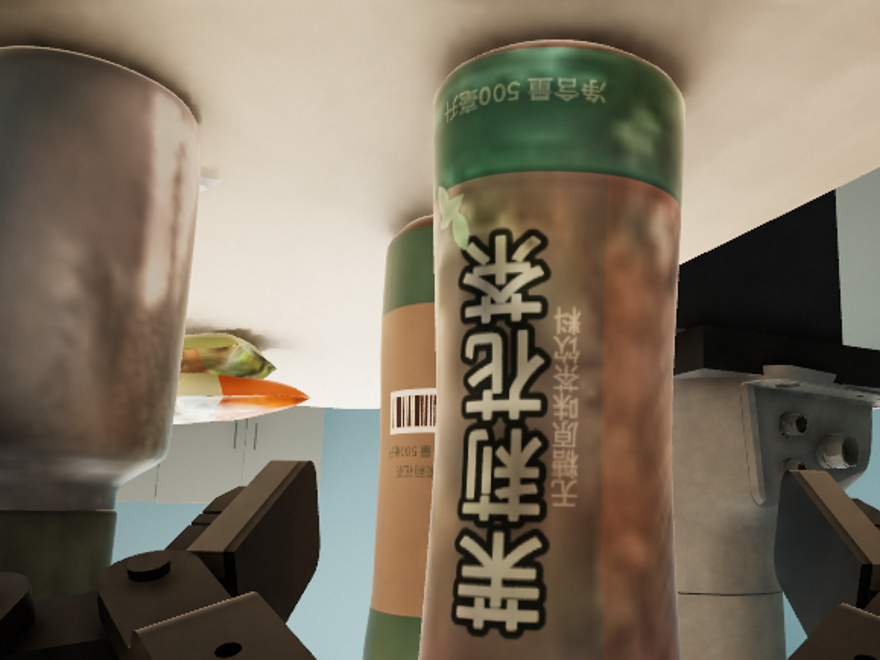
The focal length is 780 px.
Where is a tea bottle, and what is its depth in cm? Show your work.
Position in the image: (544, 166)
Edges: (436, 357), (673, 359)
Size in the image = sqrt((673 - 436)**2 + (359 - 357)**2) = 237 px
Real size ~ 5.4 cm
Distance = focal length * real size / size in the image = 780 * 5.4 / 237 = 17.8 cm
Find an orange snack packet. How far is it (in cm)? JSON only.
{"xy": [243, 391], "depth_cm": 50.9}
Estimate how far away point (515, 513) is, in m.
0.16
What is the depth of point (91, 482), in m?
0.19
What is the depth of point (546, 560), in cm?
15.8
